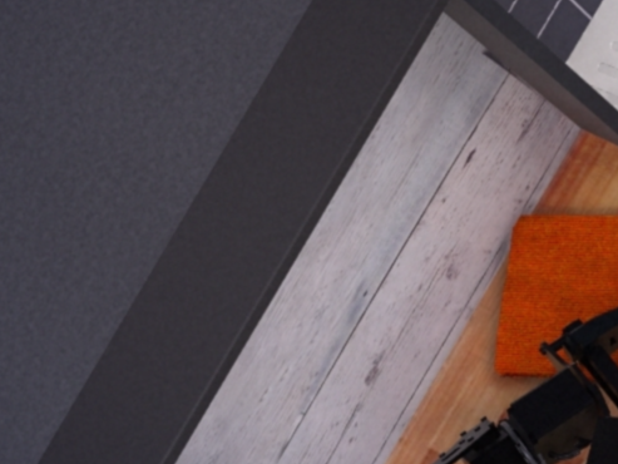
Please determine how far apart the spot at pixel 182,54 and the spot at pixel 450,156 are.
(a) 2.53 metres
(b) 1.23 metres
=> (b) 1.23 metres
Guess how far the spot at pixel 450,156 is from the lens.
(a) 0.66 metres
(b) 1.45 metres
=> (b) 1.45 metres
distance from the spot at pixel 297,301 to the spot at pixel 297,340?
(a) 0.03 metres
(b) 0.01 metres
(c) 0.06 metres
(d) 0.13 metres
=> (a) 0.03 metres
